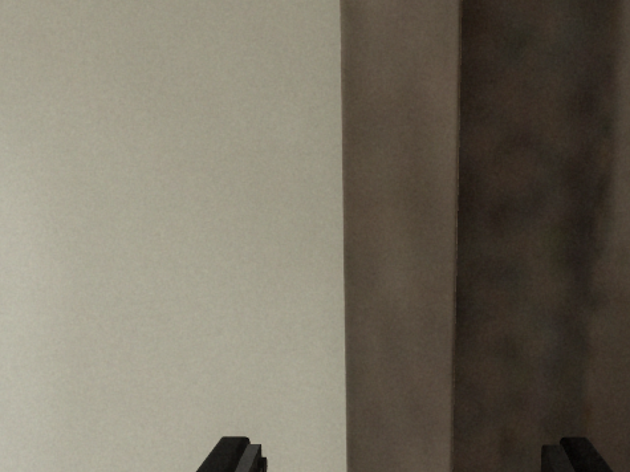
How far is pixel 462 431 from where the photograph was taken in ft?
0.543

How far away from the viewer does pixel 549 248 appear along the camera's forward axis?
0.156 meters

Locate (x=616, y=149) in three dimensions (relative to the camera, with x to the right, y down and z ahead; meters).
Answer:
(0.057, -0.016, 0.150)

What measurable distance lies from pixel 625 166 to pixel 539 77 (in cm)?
2.4

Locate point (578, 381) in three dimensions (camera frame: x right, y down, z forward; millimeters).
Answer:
(53, 29, 161)

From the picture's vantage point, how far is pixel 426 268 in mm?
91

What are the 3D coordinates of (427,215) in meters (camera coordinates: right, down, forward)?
(0.013, -0.002, 0.090)

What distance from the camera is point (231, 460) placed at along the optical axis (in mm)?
119

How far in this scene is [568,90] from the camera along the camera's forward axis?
14.9 centimetres

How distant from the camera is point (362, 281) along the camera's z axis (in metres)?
0.092

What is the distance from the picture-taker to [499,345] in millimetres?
161

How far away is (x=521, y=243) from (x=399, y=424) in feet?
0.232

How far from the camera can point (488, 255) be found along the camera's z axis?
157mm

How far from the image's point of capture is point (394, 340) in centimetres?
9.3
